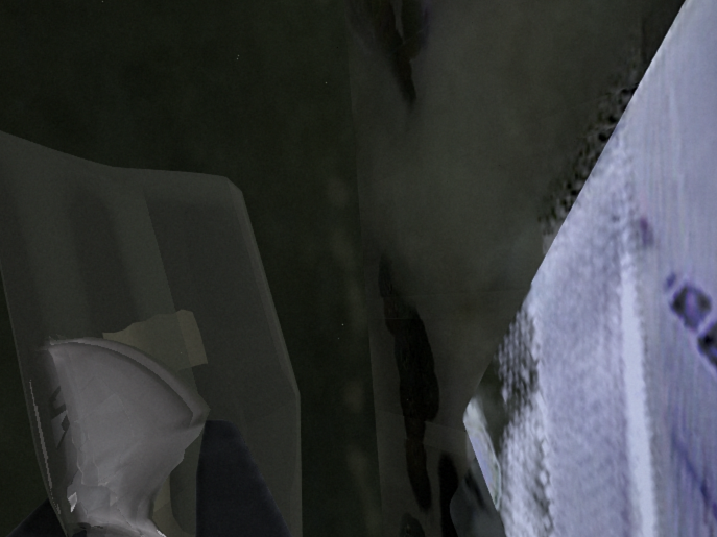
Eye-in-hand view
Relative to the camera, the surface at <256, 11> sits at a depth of 339 millimeters.
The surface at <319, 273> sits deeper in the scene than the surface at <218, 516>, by 269 millimeters.
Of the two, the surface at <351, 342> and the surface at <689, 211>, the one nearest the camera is the surface at <689, 211>.
